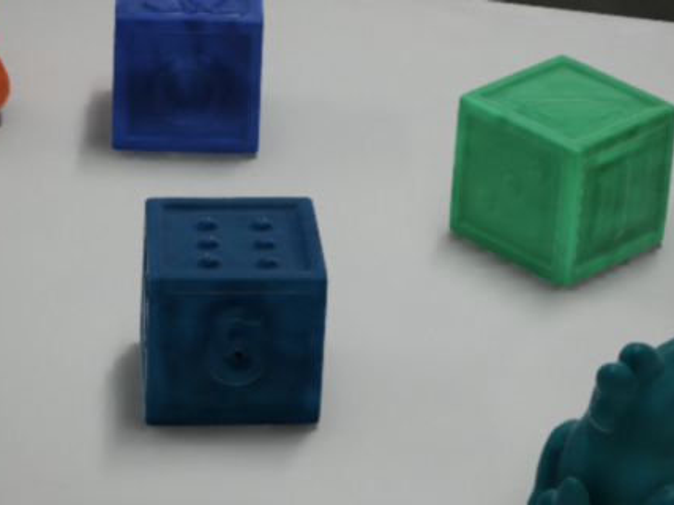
the dark blue cube at (265,280) distance from viewpoint ... 100cm.
depth reading for the spot at (163,387) ... 101cm.
real distance the green cube at (527,190) to the dark blue cube at (265,280) ... 14cm.
viewer distance to the spot at (425,382) ... 105cm.
measured depth of the green cube at (527,190) ... 111cm.
straight-line distance the spot at (425,382) to the spot at (174,180) ... 16cm.
viewer distance to the spot at (469,313) ... 109cm.
estimated depth of the spot at (19,442) ... 101cm.
